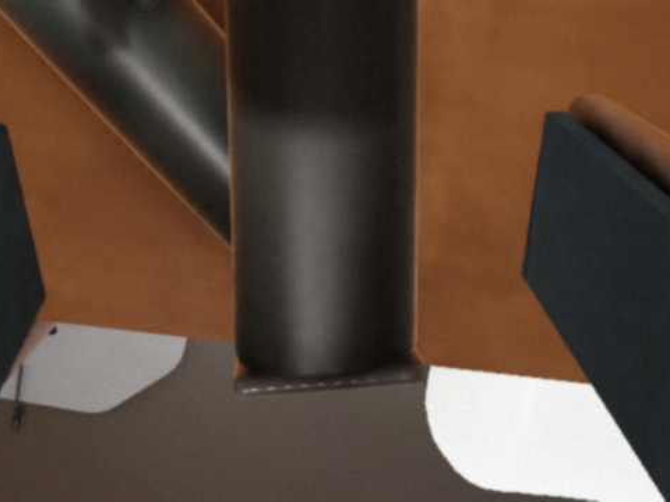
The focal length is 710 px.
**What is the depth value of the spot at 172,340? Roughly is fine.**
approximately 1.08 metres

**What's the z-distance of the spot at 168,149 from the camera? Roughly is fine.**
approximately 0.13 metres

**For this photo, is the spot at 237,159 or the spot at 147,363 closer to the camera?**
the spot at 237,159

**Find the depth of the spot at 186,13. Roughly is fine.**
approximately 0.13 metres

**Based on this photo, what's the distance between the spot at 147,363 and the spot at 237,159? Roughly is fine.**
approximately 1.05 metres

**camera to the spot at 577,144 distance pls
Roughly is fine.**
approximately 0.07 metres

